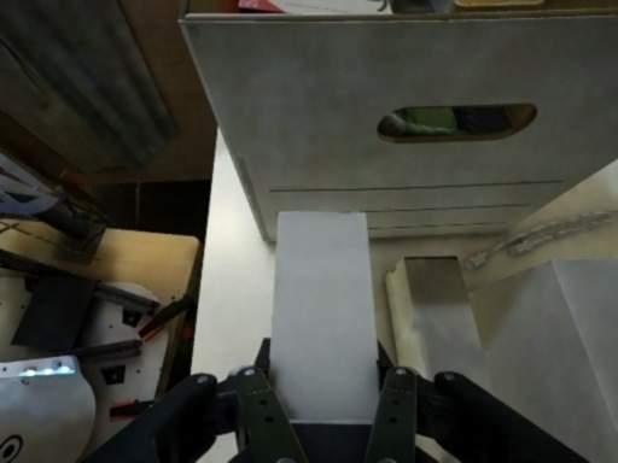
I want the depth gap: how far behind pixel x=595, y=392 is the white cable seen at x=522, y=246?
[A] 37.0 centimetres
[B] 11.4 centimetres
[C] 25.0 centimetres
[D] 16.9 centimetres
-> [D] 16.9 centimetres
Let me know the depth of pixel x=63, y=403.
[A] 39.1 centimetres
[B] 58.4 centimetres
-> [A] 39.1 centimetres
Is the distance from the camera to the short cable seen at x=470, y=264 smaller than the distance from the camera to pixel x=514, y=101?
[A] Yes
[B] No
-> [B] No
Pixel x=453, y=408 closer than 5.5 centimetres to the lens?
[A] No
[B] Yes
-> [A] No
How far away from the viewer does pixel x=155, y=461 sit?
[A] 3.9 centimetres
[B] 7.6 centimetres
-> [B] 7.6 centimetres
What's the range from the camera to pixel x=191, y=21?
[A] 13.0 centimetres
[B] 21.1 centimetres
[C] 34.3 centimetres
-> [A] 13.0 centimetres
